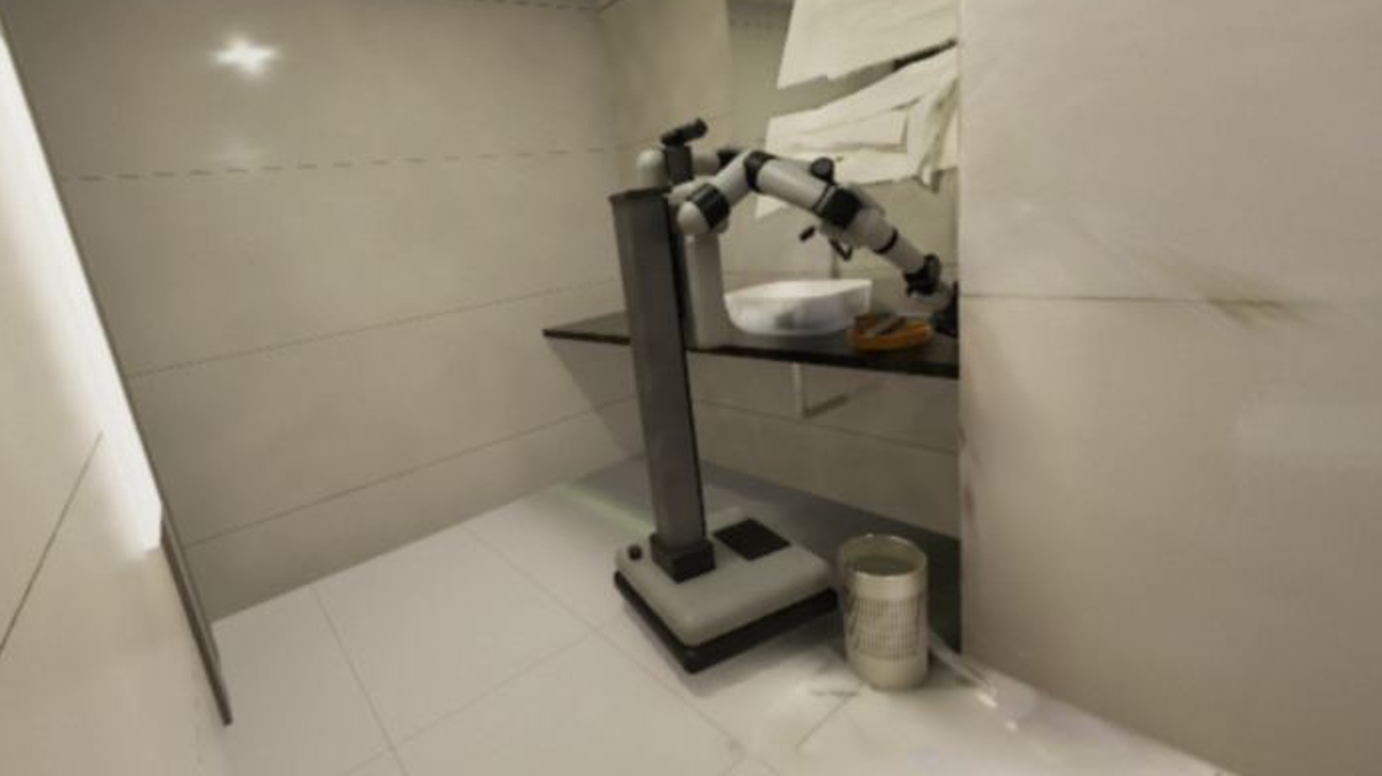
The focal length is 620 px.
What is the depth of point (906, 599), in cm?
142.3
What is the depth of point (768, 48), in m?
2.169
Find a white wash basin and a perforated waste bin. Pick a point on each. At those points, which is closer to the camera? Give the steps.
White wash basin: pixel (786, 306), depth ≈ 188.4 cm
Perforated waste bin: pixel (876, 581), depth ≈ 142.1 cm
Comparison: 142.1 < 188.4
Closer: perforated waste bin
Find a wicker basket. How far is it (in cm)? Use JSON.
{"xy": [920, 336], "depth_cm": 160.4}
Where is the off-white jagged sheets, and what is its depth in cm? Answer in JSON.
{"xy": [868, 126], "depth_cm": 192.2}
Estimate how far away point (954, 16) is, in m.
1.674
